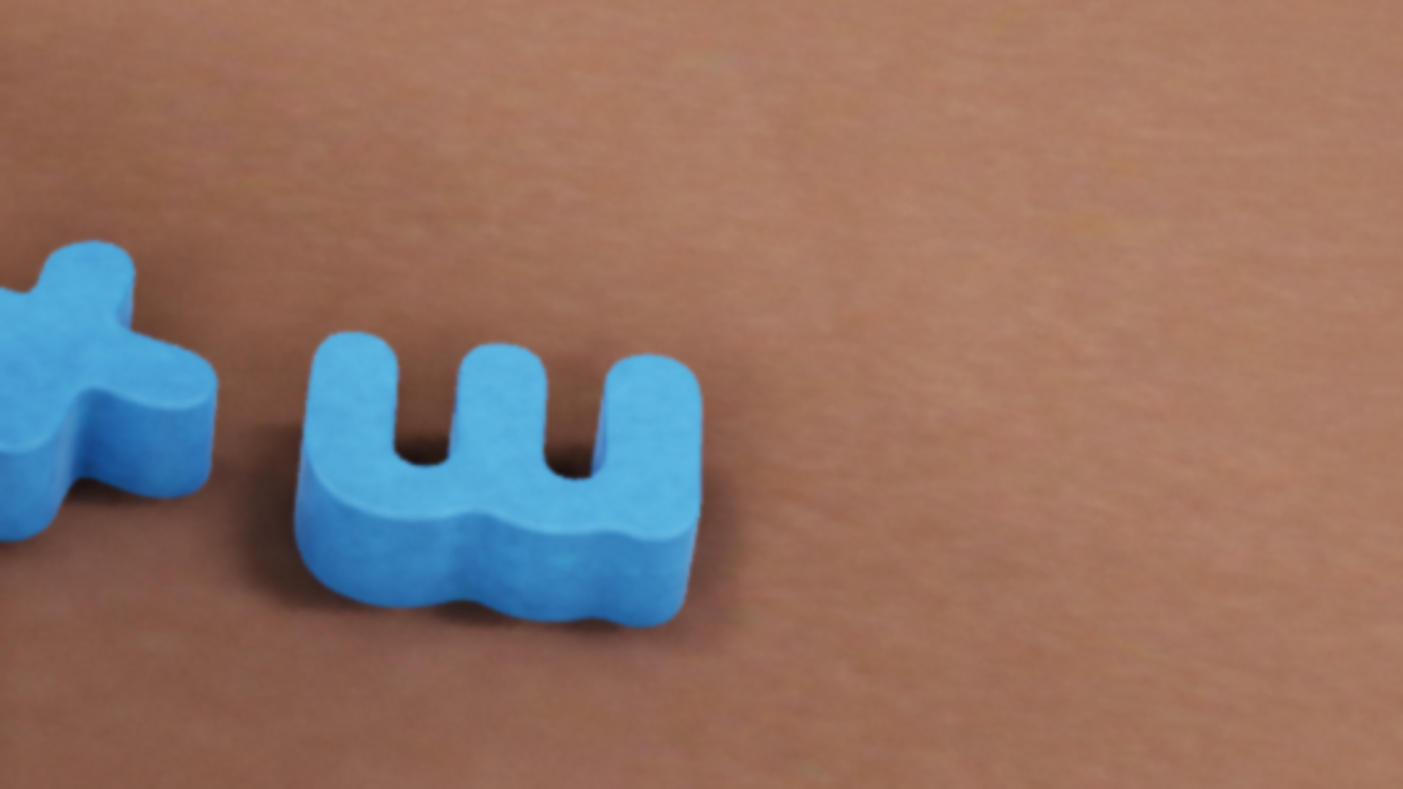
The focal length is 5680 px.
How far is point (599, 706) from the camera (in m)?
0.50
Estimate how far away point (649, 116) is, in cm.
55.7
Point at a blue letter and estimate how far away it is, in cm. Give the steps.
Location: (578, 557)
Opposite edges: (301, 465), (699, 496)
Size in the image = sqrt((699 - 301)^2 + (496 - 465)^2) = 399 px
Actual size: about 3.5 cm
Distance = focal length * actual size / size in the image = 5680 * 3.5 / 399 = 49.8 cm
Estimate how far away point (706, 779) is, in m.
0.49
